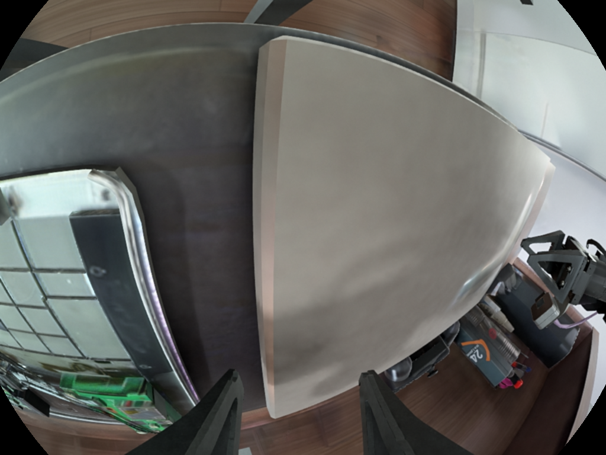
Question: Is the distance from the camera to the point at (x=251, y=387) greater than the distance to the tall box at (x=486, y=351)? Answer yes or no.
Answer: no

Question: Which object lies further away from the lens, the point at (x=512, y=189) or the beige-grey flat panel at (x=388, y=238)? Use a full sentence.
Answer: As for the point at (x=512, y=189) and the beige-grey flat panel at (x=388, y=238), the farther away is the point at (x=512, y=189).

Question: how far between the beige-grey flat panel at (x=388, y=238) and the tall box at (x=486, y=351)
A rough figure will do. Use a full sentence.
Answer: In the real scene, the beige-grey flat panel at (x=388, y=238) and the tall box at (x=486, y=351) are separated by 36 centimeters, point to point.

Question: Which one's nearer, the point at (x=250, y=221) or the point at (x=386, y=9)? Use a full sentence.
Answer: Of the point at (x=250, y=221) and the point at (x=386, y=9), the lower depth value goes to the point at (x=250, y=221).

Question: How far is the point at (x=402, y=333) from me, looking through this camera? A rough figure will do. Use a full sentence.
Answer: The distance between the camera and the point at (x=402, y=333) comes out to 15 centimeters.

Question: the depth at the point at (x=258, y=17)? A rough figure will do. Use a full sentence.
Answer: In camera coordinates, the point at (x=258, y=17) has a depth of 34 centimeters.

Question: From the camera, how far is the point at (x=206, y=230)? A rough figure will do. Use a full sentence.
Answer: Looking through the camera, the point at (x=206, y=230) is about 8 centimeters away.

